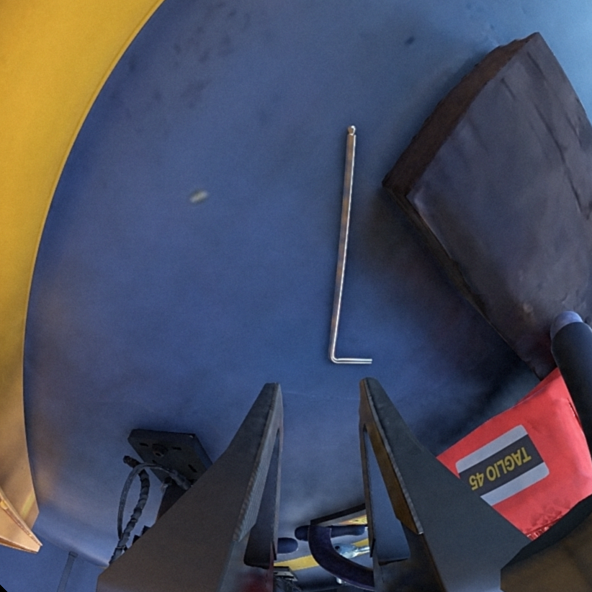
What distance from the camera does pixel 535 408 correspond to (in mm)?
127

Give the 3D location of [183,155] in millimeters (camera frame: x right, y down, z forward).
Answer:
(-59, -71, 134)

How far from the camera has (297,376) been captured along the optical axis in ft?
0.659

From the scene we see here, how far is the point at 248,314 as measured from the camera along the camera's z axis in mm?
178

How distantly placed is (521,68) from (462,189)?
66 mm

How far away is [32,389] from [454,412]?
0.435 m

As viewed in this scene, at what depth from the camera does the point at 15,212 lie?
0.333 ft

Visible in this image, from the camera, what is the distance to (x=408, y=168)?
0.374ft

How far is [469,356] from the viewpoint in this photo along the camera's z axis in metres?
0.196

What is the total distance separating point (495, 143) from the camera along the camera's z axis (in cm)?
9.1

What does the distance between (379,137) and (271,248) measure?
0.268ft

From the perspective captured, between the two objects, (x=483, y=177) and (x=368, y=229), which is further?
(x=368, y=229)

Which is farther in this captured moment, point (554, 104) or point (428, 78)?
point (428, 78)

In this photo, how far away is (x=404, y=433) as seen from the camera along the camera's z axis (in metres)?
0.066

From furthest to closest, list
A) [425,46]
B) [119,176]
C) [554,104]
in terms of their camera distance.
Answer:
[119,176], [425,46], [554,104]

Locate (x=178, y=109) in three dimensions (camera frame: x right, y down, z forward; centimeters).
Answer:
(-6.1, -9.4, 12.2)

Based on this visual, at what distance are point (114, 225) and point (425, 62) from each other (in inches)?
7.73
